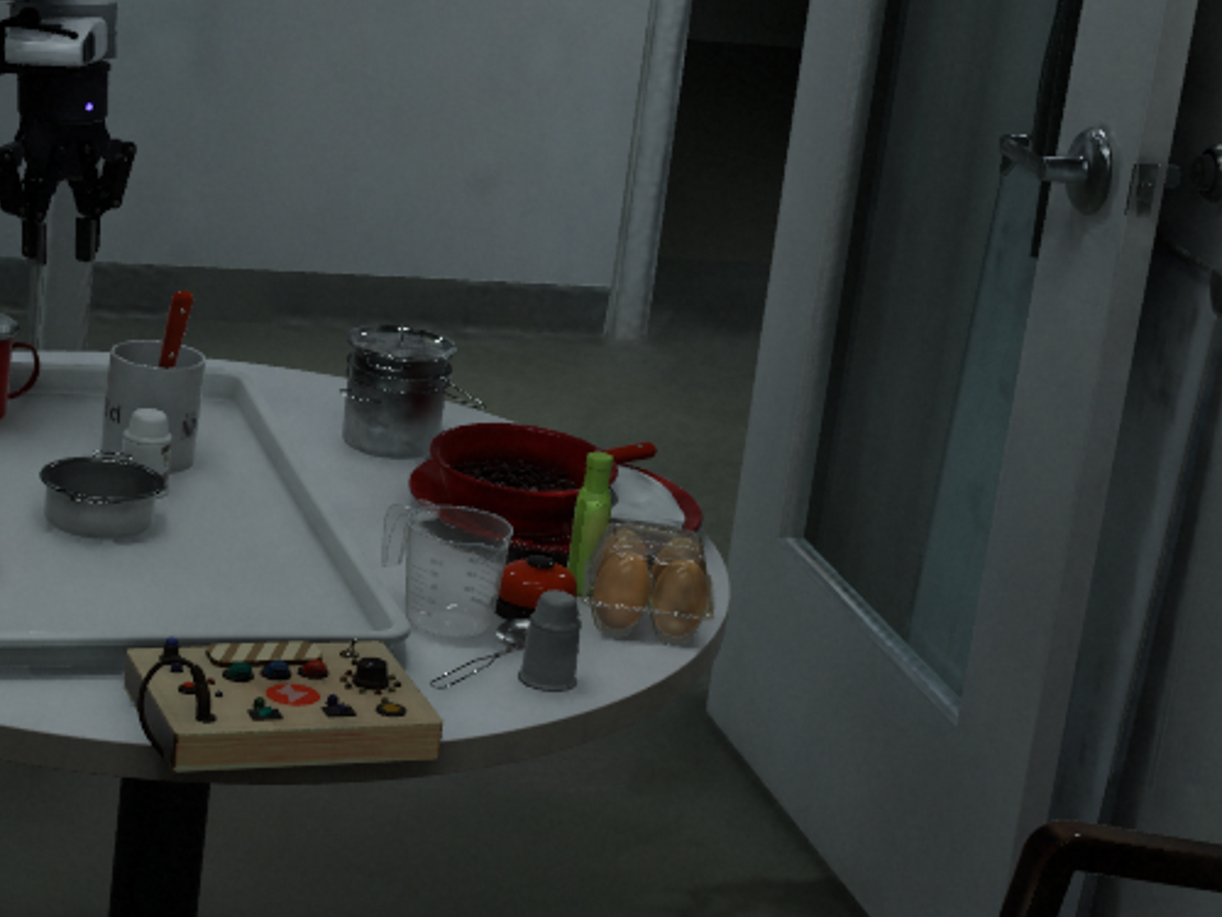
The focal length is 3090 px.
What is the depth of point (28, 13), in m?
2.531
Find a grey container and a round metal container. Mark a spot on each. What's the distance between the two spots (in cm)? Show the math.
Grey container: at (548, 663), depth ≈ 233.1 cm
Round metal container: at (103, 490), depth ≈ 255.8 cm
Gap across the image ≈ 40.6 cm
Depth gap = 255.8 − 233.1 = 22.7 cm
Distance = √(gap across the image² + depth gap²) = √(40.6² + 22.7²) = 46.5 cm
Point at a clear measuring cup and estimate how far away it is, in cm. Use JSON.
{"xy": [438, 578], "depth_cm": 238.1}
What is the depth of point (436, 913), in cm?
355.6
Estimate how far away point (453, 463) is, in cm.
268.5
